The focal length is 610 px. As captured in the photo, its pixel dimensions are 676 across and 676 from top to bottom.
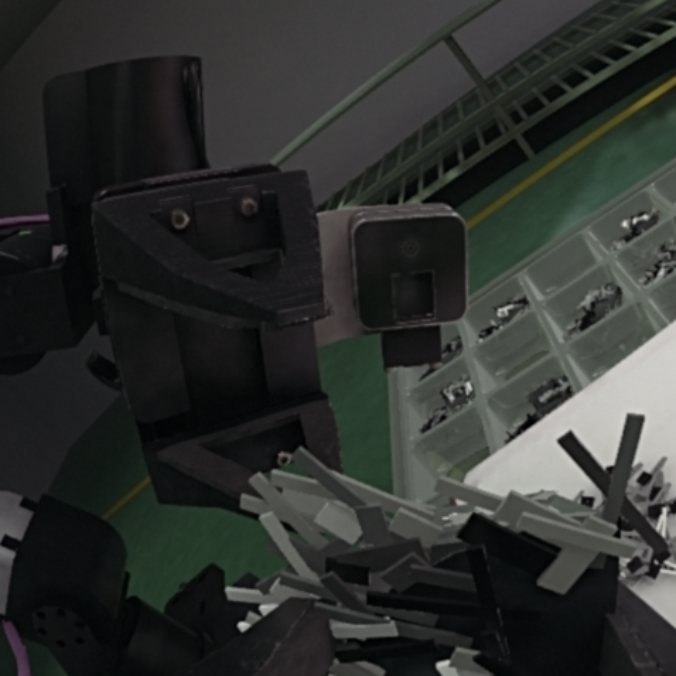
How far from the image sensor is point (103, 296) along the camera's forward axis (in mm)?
185

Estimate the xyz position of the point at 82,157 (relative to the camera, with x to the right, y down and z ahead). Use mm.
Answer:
(-115, -77, 249)

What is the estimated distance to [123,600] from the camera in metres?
0.366

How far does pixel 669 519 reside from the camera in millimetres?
238

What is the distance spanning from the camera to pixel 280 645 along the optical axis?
67 millimetres

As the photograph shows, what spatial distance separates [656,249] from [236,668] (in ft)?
2.392

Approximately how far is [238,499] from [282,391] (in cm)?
6.2

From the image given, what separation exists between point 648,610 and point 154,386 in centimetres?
16.1

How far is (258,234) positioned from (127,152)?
102 millimetres

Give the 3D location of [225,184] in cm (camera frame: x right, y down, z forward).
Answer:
(-3.5, -4.5, 17.9)

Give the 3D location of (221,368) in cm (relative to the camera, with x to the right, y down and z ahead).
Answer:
(-4.0, 1.0, 20.8)

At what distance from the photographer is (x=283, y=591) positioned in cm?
8.4

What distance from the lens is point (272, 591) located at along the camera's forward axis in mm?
85

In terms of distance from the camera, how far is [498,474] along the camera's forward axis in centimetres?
35.3

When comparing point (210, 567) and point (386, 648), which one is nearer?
point (386, 648)

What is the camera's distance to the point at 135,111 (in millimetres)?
237

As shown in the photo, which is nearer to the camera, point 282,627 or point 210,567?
point 282,627

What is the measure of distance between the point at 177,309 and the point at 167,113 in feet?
0.442

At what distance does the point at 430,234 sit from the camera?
0.210 meters

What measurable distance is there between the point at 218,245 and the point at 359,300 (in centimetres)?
6.2
